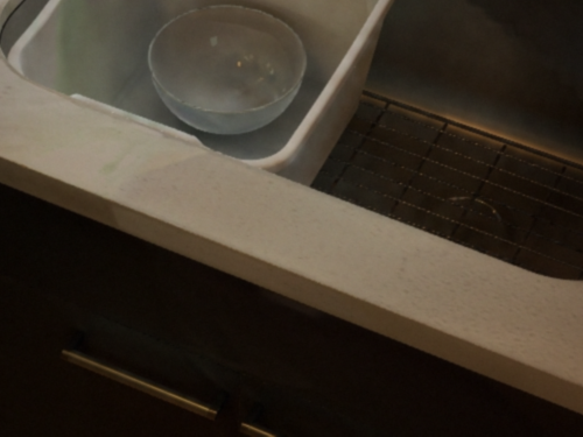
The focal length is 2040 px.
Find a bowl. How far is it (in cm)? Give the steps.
Position in the image: (254, 73)
Opposite edges: (149, 69), (305, 69)
Span in the image = 305 - 149 = 156 px
True span ≈ 16.7 cm
Depth = focal length · true span / span in the image = 2040 · 16.7 / 156 = 218.4 cm
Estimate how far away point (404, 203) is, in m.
2.157
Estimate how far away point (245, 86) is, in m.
2.247
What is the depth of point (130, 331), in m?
1.978
